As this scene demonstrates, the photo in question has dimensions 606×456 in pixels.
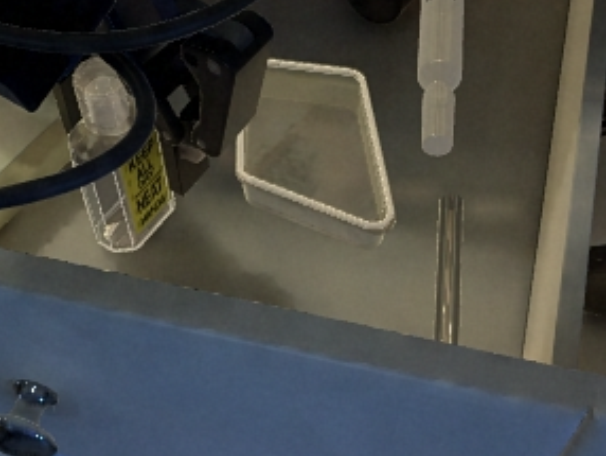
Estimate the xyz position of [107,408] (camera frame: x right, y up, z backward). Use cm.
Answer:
(-7.5, -6.9, -35.4)

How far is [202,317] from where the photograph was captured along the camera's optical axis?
29.0cm

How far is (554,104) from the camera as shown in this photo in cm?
51.5

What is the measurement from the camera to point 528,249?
459 mm

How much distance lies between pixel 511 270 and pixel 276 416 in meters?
0.176

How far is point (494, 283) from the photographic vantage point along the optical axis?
1.467 feet

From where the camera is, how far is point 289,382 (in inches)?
11.74

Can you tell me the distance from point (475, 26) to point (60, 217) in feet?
0.857

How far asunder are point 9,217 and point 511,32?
0.299m

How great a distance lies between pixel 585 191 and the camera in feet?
1.264

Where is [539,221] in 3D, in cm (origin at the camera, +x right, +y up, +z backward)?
(11.9, 0.3, -46.9)

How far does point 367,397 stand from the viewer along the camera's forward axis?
11.55 inches

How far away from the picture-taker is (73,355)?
32.1cm

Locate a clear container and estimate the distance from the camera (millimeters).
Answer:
(314, 172), 458 millimeters
